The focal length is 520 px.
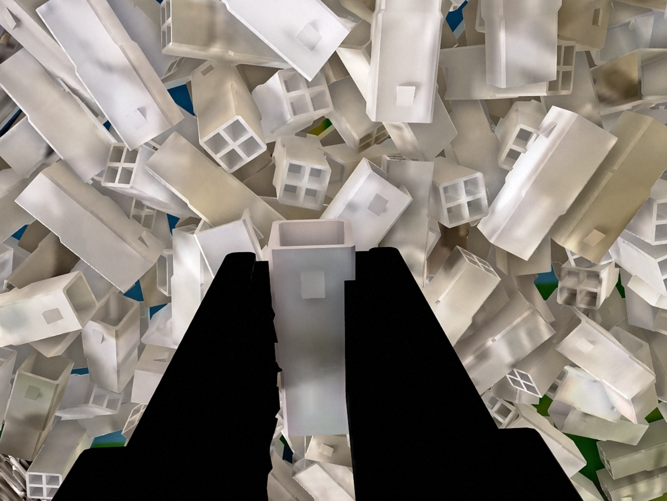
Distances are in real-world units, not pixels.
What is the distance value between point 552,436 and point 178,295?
0.326 feet

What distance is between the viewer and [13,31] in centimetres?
9.6

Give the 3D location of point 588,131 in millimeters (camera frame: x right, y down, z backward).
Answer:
(43, -20, -89)

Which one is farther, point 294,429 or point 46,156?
point 46,156

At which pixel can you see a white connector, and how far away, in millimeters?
(601, 354), 122 millimeters

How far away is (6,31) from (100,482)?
0.361ft

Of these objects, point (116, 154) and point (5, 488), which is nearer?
point (116, 154)

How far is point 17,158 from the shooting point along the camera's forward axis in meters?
0.110

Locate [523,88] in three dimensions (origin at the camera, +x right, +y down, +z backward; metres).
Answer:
(0.033, -0.028, -0.091)

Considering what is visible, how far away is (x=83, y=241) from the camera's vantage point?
0.101 metres

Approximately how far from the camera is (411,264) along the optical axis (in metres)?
0.102

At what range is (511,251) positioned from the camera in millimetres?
97

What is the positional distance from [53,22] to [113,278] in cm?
4.7

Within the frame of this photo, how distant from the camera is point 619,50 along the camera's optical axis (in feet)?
0.341

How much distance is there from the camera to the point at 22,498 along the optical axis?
5.90 inches

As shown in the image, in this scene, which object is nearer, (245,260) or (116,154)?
(245,260)

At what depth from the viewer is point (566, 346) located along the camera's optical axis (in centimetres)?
12.0

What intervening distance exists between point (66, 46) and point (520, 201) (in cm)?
8.2
